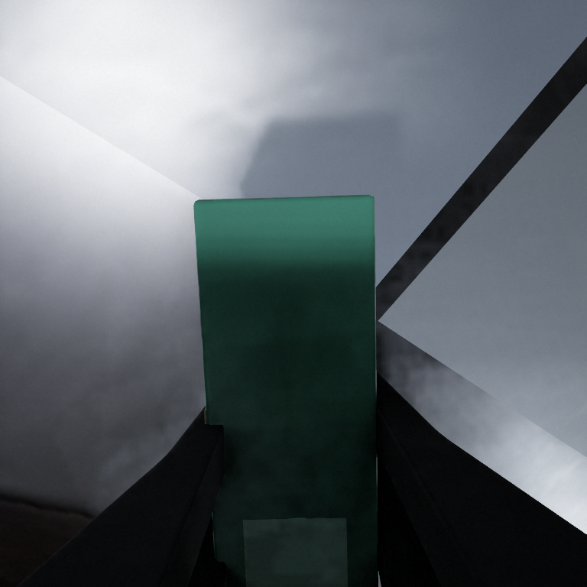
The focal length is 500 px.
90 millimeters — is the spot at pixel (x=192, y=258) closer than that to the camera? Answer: No
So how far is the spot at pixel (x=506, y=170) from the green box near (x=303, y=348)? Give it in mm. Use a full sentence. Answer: The real-world distance between the spot at pixel (x=506, y=170) and the green box near (x=303, y=348) is approximately 75 millimeters.
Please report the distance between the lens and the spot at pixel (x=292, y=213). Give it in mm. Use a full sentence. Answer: Seen from the camera, the spot at pixel (x=292, y=213) lies at a depth of 85 millimeters.
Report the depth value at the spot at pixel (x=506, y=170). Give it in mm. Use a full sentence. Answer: The camera depth at the spot at pixel (x=506, y=170) is 124 millimeters.
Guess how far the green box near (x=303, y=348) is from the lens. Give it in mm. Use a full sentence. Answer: From the lens, the green box near (x=303, y=348) is about 88 millimeters away.
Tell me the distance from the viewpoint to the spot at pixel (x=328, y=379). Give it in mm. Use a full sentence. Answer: From the viewpoint of this photo, the spot at pixel (x=328, y=379) is 89 millimeters away.
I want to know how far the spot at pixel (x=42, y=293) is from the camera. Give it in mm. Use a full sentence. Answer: The camera is separated from the spot at pixel (x=42, y=293) by 139 millimeters.
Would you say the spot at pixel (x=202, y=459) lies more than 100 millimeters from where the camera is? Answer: No
